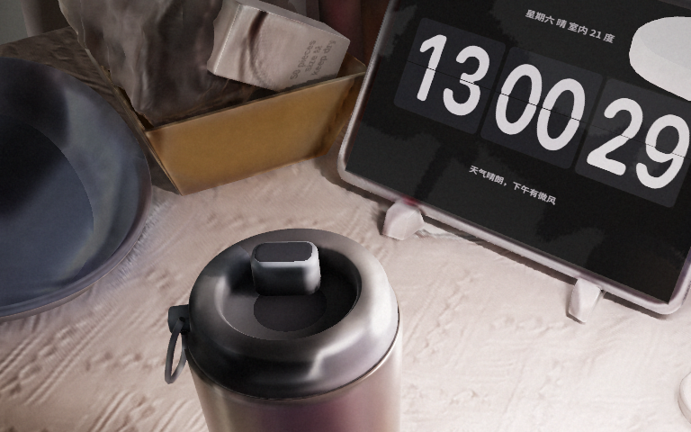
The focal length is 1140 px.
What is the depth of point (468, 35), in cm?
73.0
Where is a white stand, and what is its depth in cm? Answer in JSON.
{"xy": [402, 225], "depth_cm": 74.0}
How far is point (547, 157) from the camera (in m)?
0.703
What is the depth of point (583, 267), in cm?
69.1
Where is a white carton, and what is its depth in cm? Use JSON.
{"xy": [269, 45], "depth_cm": 75.1}
